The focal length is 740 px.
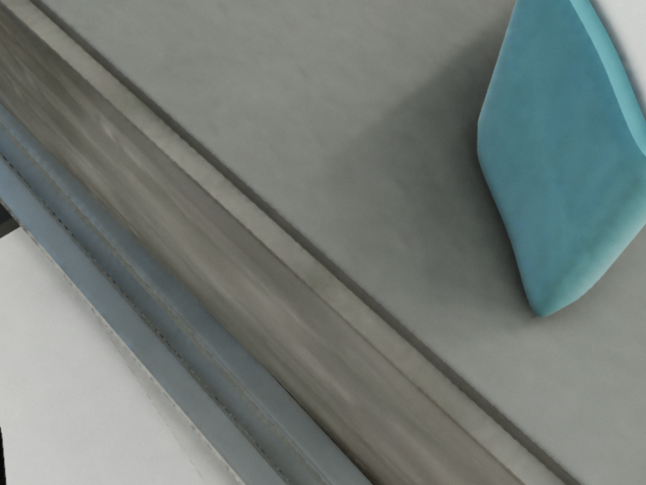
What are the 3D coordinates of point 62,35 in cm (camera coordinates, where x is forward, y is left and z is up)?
(23.4, 8.2, 6.5)

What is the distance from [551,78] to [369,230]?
0.220ft

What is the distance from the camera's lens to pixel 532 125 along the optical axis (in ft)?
0.531

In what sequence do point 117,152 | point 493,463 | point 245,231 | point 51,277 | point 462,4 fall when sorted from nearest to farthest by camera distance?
1. point 493,463
2. point 245,231
3. point 462,4
4. point 117,152
5. point 51,277

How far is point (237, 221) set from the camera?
205 mm

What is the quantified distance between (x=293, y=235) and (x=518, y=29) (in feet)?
0.265

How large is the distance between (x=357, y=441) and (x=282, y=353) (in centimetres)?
4.6

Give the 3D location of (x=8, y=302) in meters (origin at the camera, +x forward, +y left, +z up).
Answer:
(0.387, 0.163, -0.031)

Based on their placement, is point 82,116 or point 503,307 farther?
point 82,116

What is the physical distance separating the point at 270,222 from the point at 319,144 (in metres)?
0.027

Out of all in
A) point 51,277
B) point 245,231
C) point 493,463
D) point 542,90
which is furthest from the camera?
point 51,277

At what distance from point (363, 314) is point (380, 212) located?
0.029m

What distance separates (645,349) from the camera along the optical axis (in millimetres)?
182

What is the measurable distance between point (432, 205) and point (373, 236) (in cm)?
1.9

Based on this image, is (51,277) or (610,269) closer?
(610,269)

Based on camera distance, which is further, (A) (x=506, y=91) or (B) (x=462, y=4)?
(B) (x=462, y=4)

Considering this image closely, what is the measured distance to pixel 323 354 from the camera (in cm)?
23.3

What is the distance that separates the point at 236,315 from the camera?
0.299 metres

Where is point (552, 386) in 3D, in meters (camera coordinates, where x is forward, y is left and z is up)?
(0.178, -0.056, -0.035)

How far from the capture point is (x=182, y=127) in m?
0.213

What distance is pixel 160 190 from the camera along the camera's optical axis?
0.250 meters

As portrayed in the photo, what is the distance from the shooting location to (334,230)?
0.197 m

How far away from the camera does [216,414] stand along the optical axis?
0.322 m
